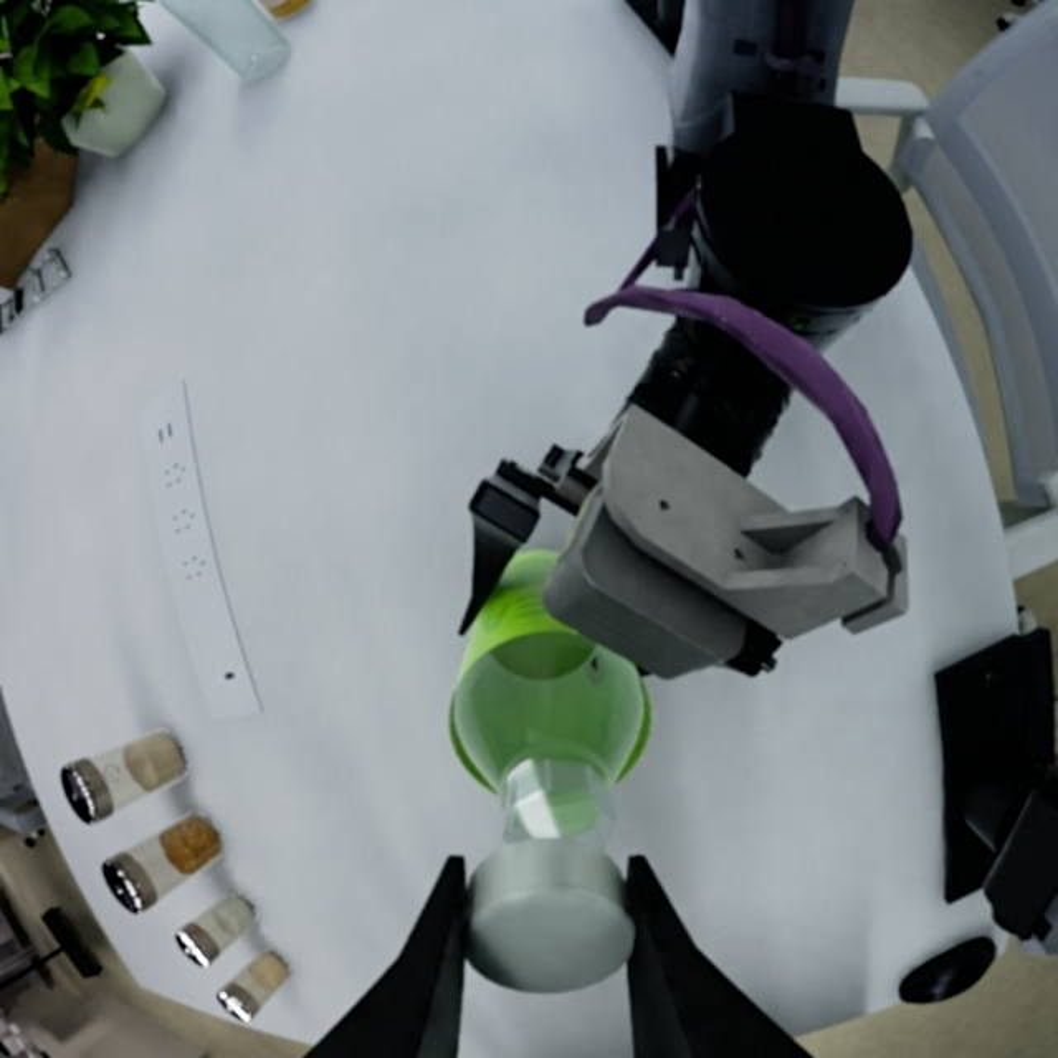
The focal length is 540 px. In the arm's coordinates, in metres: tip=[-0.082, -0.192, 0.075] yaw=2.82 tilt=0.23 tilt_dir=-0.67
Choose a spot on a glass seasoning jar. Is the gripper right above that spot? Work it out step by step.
Glass seasoning jar: pixel (133, 784)
Where the gripper would land: (572, 822)
Error right in the image ≈ -0.390 m
Error up in the image ≈ -0.150 m (measured parallel to the ground, though from here the point appears above the landing spot)
Image right, in the arm's axes = (cos(yaw), sin(yaw)) = (cos(2.82), sin(2.82)) = (-0.949, 0.316)
Image up, in the arm's axes = (-sin(yaw), cos(yaw)) = (-0.316, -0.949)
Move = error right × image right + error up × image up = -0.390 × (-0.949, 0.316) + (-0.150) × (-0.316, -0.949) = (0.418, 0.019) m
Goal = tip + move = (-0.082, -0.192) + (0.418, 0.019) = (0.336, -0.173) m
Distance to move = √(0.418² + 0.019²) = 0.418 m
Lined up (within 0.02 m)? 0.418 ≥ 0.02, so no
